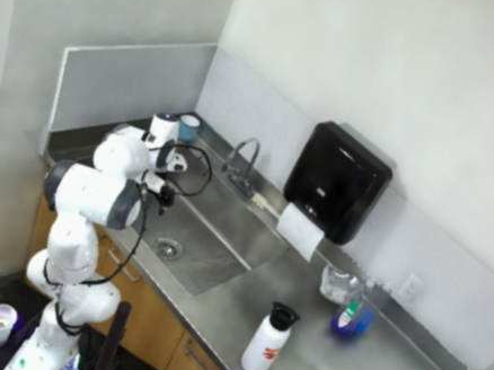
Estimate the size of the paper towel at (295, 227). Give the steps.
Physical span ≈ 19.2 cm
Edge pixels: (281, 213), (315, 246)
Span in the image = √((315 - 281)² + (246 - 213)²) = 47 px
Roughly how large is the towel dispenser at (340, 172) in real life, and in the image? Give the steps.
Physical span ≈ 38.2 cm
Edge pixels: (310, 220), (364, 136)
Span in the image = √((364 - 310)² + (220 - 136)²) = 100 px
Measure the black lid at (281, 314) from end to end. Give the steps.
Physical span ≈ 7.7 cm
Edge pixels: (271, 325), (289, 308)
Span in the image = √((289 - 271)² + (325 - 308)²) = 25 px
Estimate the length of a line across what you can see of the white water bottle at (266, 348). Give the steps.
Physical span ≈ 9.0 cm
Edge pixels: (251, 339), (276, 354)
Span in the image = √((276 - 251)² + (354 - 339)²) = 29 px
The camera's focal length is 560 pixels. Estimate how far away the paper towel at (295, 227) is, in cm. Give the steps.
Distance = focal length · physical span / span in the image = 560 · 19.2 / 47 = 228.8 cm
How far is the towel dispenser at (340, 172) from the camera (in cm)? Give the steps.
Distance = focal length · physical span / span in the image = 560 · 38.2 / 100 = 213.9 cm
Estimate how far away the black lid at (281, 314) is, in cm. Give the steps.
Distance = focal length · physical span / span in the image = 560 · 7.7 / 25 = 172.5 cm
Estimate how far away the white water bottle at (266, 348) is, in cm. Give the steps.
Distance = focal length · physical span / span in the image = 560 · 9.0 / 29 = 173.8 cm
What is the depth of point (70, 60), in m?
2.023
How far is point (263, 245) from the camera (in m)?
2.451
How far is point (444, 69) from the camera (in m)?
1.919
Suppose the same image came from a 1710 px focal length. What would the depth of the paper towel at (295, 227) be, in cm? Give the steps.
Distance = focal length · physical span / span in the image = 1710 · 19.2 / 47 = 698.6 cm
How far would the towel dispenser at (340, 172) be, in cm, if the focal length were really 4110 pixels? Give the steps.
Distance = focal length · physical span / span in the image = 4110 · 38.2 / 100 = 1570.0 cm
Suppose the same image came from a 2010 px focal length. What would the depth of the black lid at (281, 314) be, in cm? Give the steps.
Distance = focal length · physical span / span in the image = 2010 · 7.7 / 25 = 619.1 cm
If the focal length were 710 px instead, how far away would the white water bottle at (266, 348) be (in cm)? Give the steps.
Distance = focal length · physical span / span in the image = 710 · 9.0 / 29 = 220.3 cm
